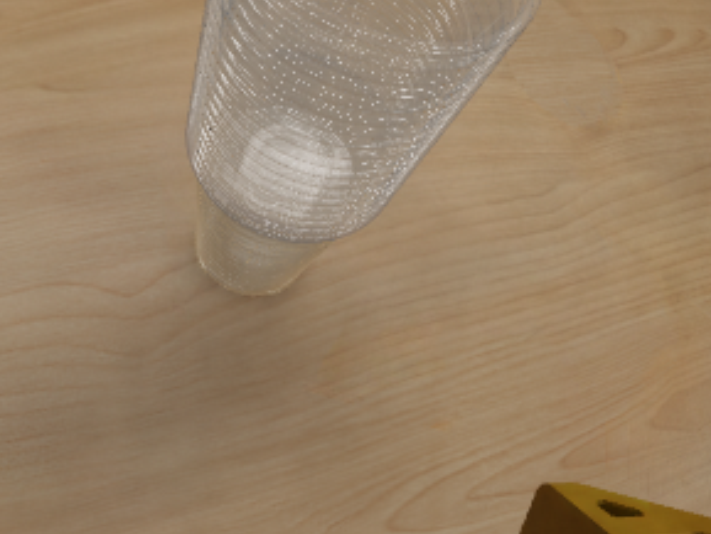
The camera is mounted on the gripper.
- Find the depth of the clear plastic cup at (217, 247). (Unit: millimeters)
- roughly 256mm
- Tell me the distance from the viewpoint to point (658, 215). (Unit: millimeters)
- roughly 387mm
- i need the depth for point (520, 345)
(Unit: millimeters)
- roughly 332mm
